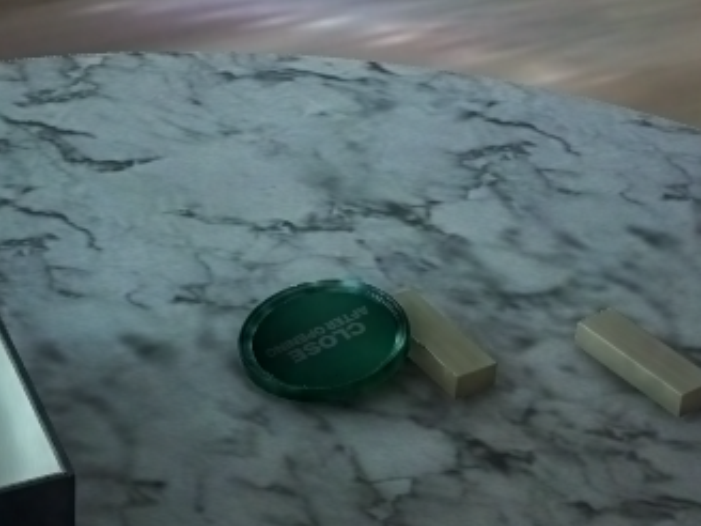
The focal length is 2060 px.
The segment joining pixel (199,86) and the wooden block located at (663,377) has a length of 0.4 meters.
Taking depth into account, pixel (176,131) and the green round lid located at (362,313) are 0.2 meters apart.
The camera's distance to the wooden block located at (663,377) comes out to 1.0 meters.
